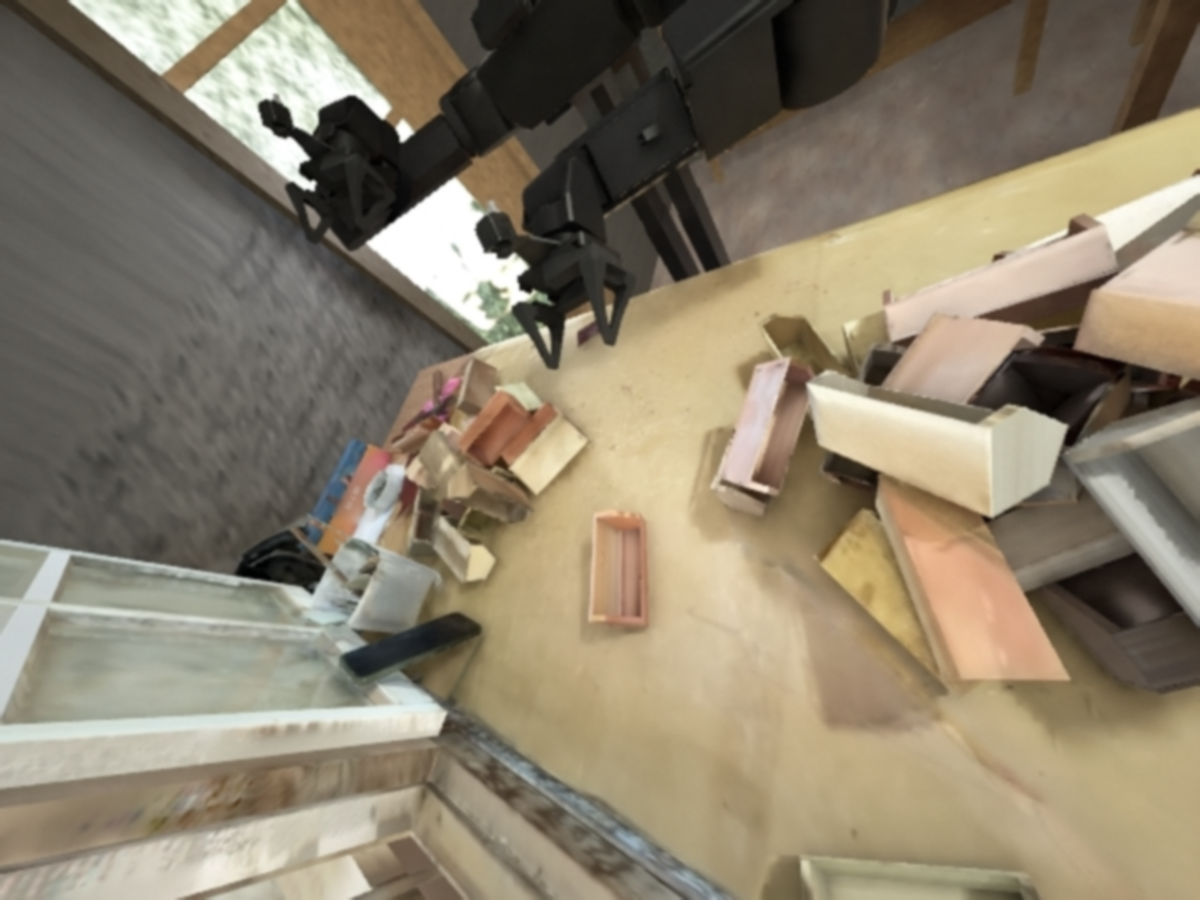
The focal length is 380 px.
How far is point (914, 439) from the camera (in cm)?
22.7
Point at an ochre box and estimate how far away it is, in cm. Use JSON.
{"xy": [855, 557], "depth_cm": 31.1}
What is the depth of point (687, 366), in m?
0.571
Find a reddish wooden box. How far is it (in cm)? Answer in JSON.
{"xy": [623, 557], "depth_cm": 48.6}
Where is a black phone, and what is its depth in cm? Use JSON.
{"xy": [415, 640], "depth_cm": 52.9}
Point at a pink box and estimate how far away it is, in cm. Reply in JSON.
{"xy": [754, 449], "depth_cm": 34.8}
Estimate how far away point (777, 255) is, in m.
0.564
